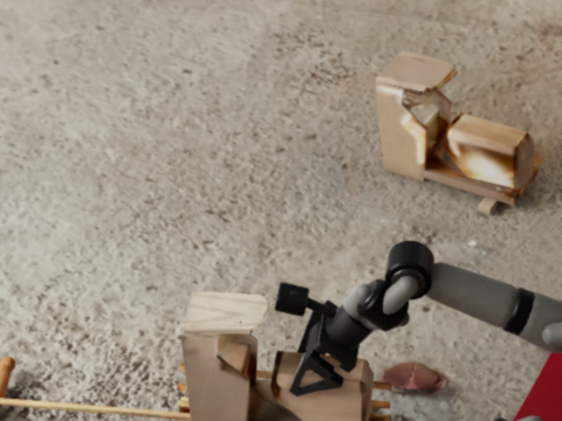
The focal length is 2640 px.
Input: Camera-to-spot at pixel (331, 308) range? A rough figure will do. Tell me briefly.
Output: About 3.7 m.
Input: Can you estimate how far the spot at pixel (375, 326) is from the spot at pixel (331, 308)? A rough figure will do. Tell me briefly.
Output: Roughly 0.1 m.
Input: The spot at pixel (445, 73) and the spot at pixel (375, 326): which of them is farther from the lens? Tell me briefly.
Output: The spot at pixel (445, 73), it's more distant.
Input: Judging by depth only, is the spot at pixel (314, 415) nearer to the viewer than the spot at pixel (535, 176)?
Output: Yes
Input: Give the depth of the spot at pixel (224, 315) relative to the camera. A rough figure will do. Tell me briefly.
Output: It's roughly 3.7 m from the lens.
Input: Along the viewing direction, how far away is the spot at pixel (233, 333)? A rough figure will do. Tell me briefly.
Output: 3.8 m from the camera.
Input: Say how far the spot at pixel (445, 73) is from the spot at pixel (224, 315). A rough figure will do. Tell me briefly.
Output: Around 0.9 m, point to point.
